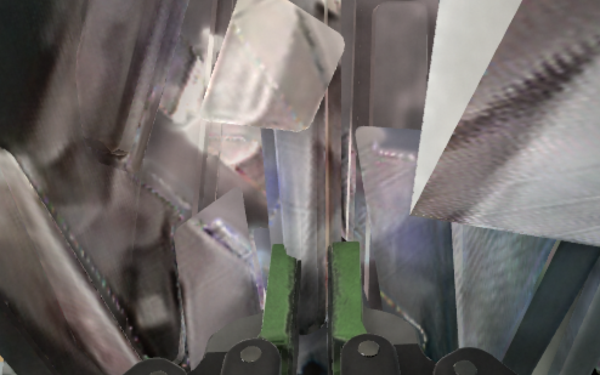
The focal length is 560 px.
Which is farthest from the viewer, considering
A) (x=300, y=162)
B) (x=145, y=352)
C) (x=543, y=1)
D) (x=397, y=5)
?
(x=397, y=5)

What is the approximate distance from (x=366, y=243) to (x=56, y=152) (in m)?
0.097

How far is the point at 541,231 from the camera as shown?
0.085m

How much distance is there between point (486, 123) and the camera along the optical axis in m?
0.059

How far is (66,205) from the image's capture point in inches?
5.95

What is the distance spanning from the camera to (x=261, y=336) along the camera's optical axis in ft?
0.407

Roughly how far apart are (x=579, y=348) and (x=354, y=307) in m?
0.052

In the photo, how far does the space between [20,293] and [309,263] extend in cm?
6.8

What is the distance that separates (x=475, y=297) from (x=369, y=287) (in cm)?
3.8

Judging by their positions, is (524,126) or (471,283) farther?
(471,283)

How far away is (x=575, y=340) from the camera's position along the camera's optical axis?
0.121 metres

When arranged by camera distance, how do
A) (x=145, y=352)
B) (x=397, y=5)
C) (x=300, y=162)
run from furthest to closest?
(x=397, y=5) → (x=145, y=352) → (x=300, y=162)

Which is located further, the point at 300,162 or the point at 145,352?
the point at 145,352

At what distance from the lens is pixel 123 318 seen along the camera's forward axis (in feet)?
0.595

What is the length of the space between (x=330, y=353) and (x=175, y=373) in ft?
0.105

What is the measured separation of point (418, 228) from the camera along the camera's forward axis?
15.6 centimetres

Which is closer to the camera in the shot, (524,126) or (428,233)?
(524,126)

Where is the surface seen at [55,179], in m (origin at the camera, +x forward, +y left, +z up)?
(0.147, 0.062, 0.002)

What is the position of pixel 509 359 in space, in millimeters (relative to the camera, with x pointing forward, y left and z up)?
(128, -49, -40)

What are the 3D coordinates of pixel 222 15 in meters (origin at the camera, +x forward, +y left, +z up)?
(0.212, 0.028, 0.064)

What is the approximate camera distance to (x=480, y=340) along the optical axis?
147 millimetres

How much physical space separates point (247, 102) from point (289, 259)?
45 mm

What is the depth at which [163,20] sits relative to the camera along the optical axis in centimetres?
15.3
